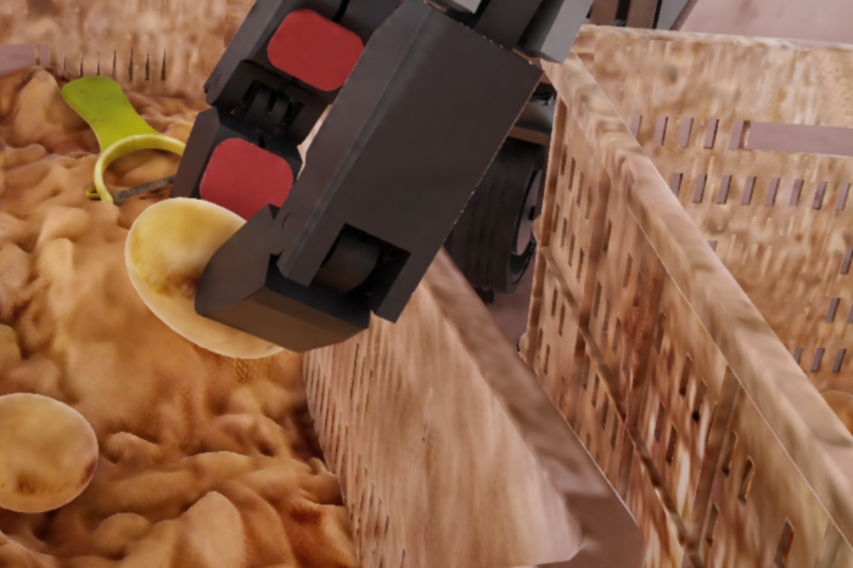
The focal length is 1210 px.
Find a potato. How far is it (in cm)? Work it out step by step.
Pixel: (0, 442)
Edge pixels: (4, 508), (48, 397)
Span in the image = sqrt((48 - 4)^2 + (508 - 397)^2) = 119 px
Real span ≈ 4.9 cm
Distance from the camera = focal length * real span / span in the image = 1210 * 4.9 / 119 = 49.8 cm
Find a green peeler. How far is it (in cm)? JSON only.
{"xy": [116, 122], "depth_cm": 68.6}
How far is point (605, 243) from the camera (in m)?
0.598
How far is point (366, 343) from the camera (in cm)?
52.2
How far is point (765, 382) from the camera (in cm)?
39.8
